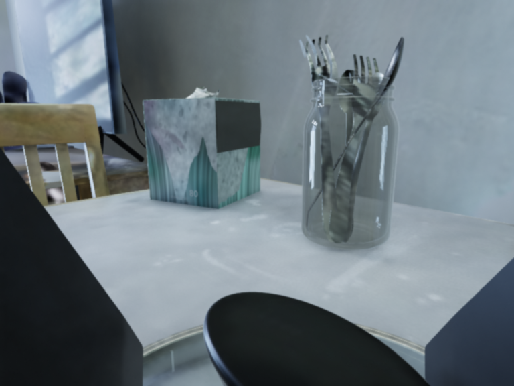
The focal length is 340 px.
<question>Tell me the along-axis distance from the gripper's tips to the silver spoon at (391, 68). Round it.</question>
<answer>about 0.18 meters</answer>
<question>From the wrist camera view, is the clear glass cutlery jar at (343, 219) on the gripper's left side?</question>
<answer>no</answer>
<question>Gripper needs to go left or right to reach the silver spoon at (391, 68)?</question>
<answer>right</answer>
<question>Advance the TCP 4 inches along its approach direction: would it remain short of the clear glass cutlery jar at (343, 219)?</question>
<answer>yes</answer>
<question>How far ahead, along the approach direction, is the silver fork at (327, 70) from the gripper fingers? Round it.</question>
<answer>about 0.21 meters</answer>
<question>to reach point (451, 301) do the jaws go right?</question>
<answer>yes</answer>
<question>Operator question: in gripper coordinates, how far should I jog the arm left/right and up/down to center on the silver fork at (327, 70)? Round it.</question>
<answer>right: 0.06 meters, then up: 0.16 meters</answer>
